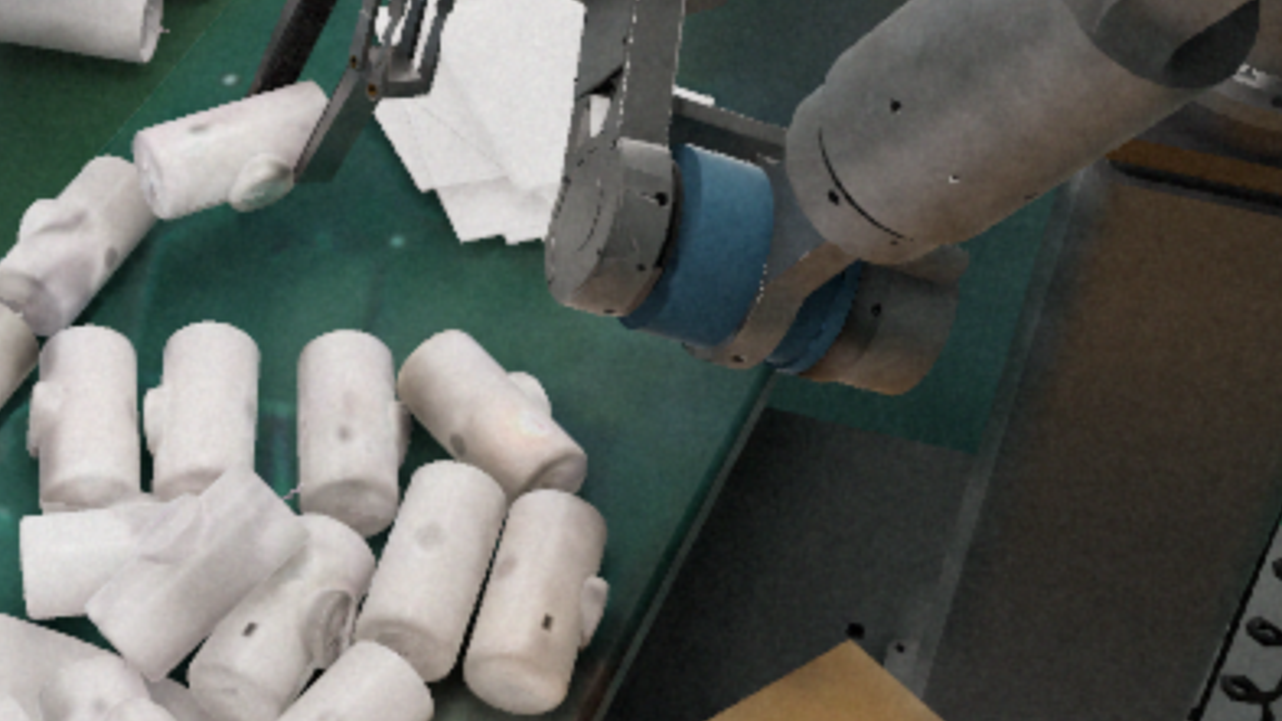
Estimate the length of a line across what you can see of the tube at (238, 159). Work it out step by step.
Real span ~ 5.2 cm
Opposite edges: (221, 104), (253, 208)
Span in the image = sqrt((253 - 221)**2 + (208 - 104)**2) = 109 px
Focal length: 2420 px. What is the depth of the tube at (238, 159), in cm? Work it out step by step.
Distance = focal length * real span / span in the image = 2420 * 5.2 / 109 = 115.4 cm
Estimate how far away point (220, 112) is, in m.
1.165
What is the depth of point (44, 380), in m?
1.128
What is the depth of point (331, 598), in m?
1.028
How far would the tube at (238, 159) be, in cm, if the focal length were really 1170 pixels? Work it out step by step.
Distance = focal length * real span / span in the image = 1170 * 5.2 / 109 = 55.8 cm
